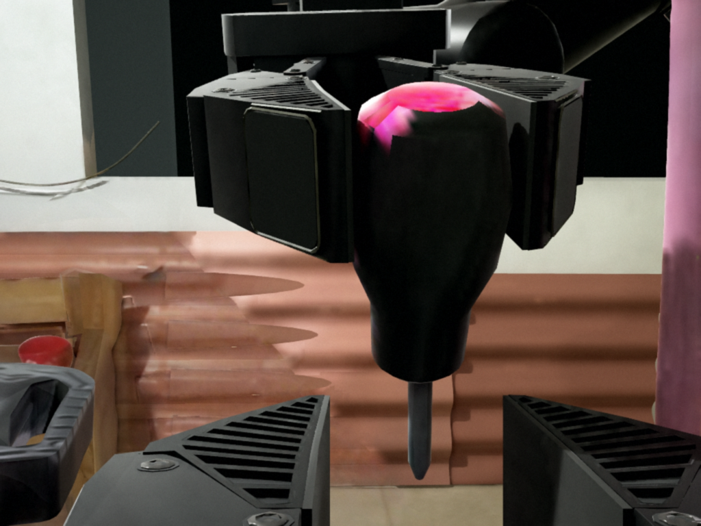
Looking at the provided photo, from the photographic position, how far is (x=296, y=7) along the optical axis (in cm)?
35.7

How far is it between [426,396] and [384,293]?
0.04 metres

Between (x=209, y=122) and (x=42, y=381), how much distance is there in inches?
6.79

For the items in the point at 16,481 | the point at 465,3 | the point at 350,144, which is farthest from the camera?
the point at 465,3

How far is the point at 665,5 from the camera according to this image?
1.636 ft

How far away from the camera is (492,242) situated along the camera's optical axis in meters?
0.13

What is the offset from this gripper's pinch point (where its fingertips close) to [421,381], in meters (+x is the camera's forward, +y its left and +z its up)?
(0.005, -0.001, 0.015)

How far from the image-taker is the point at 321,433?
0.384 ft

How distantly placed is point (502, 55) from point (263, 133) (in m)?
0.27

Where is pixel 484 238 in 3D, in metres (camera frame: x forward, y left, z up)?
(0.131, -0.024, 0.004)

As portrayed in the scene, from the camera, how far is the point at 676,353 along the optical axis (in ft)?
0.66

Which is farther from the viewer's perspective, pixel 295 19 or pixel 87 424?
pixel 87 424

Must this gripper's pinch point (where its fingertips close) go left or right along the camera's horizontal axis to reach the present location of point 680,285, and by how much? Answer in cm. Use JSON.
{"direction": "right", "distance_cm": 7.5}

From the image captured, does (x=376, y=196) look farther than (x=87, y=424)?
No

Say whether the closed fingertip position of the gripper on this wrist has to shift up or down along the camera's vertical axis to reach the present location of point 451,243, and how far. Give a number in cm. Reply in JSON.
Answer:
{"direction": "up", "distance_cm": 4.3}

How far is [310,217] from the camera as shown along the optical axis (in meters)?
0.13

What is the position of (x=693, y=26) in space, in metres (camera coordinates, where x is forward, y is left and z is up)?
(0.183, -0.085, 0.059)

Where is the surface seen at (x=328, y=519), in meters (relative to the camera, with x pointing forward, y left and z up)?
(0.140, 0.004, -0.049)

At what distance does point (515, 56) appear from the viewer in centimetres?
38.5

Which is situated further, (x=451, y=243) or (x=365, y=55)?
(x=365, y=55)

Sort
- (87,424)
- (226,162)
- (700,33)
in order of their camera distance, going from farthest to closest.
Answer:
(87,424) > (700,33) > (226,162)

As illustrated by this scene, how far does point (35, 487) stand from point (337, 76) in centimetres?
16.4

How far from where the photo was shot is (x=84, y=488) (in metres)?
0.09

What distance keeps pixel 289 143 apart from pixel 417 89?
0.99 inches

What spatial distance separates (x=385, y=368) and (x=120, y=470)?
69 mm

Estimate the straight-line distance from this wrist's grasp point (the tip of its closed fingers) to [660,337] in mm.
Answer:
96

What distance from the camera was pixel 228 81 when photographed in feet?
0.60
